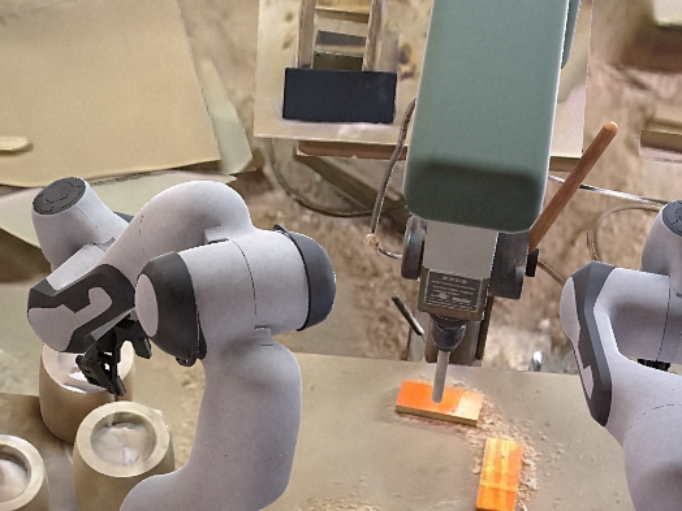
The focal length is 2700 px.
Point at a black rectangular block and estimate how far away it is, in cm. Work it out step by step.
Pixel: (335, 103)
Edges: (283, 93), (395, 97)
Size in pixels = sqrt((395 - 283)^2 + (97 - 93)^2) = 112 px
True size ≈ 15.8 cm
Depth = focal length * true size / size in pixels = 2700 * 15.8 / 112 = 380.9 cm
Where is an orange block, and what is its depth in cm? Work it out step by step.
Pixel: (452, 407)
Edges: (398, 395), (480, 410)
Size in pixels = sqrt((480 - 398)^2 + (410 - 395)^2) = 83 px
True size ≈ 11.0 cm
Depth = focal length * true size / size in pixels = 2700 * 11.0 / 83 = 357.8 cm
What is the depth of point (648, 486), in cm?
268.2
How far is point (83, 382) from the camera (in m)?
3.653
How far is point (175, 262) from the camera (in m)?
2.844
